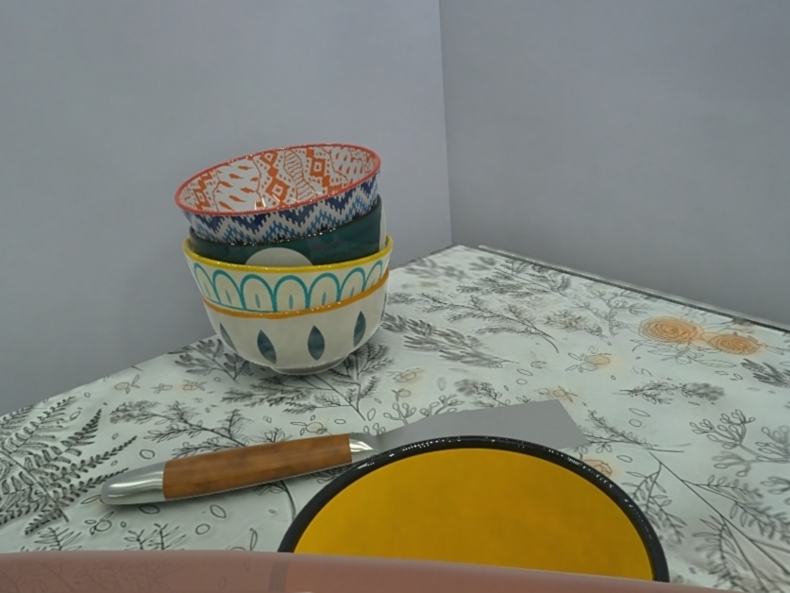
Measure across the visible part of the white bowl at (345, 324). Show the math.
Actual span ≈ 9.5 cm
Opposite edges: (220, 338), (384, 313)
Apparent span = sqrt((384 - 220)^2 + (338 - 313)^2) = 166 px
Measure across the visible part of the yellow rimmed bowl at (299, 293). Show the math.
Actual span ≈ 10.5 cm
Opposite edges: (193, 274), (384, 272)
Apparent span = sqrt((384 - 193)^2 + (274 - 272)^2) = 191 px
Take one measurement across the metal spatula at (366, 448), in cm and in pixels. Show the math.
Actual span ≈ 22.5 cm
Opposite edges: (104, 482), (574, 422)
Apparent span = sqrt((574 - 104)^2 + (482 - 422)^2) = 474 px
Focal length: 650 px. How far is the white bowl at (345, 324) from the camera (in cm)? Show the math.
Depth = focal length * actual span / apparent span = 650 * 9.5 / 166 = 37.2 cm
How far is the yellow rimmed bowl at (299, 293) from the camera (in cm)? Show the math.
Depth = focal length * actual span / apparent span = 650 * 10.5 / 191 = 35.7 cm
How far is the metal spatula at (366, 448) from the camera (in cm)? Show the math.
Depth = focal length * actual span / apparent span = 650 * 22.5 / 474 = 30.9 cm
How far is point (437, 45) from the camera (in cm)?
61.0
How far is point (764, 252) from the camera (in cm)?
46.0
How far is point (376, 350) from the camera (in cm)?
42.7
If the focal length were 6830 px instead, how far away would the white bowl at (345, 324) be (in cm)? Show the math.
Depth = focal length * actual span / apparent span = 6830 * 9.5 / 166 = 390.9 cm
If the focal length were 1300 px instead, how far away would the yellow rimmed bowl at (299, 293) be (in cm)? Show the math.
Depth = focal length * actual span / apparent span = 1300 * 10.5 / 191 = 71.5 cm
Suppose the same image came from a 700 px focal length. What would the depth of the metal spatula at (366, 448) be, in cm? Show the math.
Depth = focal length * actual span / apparent span = 700 * 22.5 / 474 = 33.2 cm
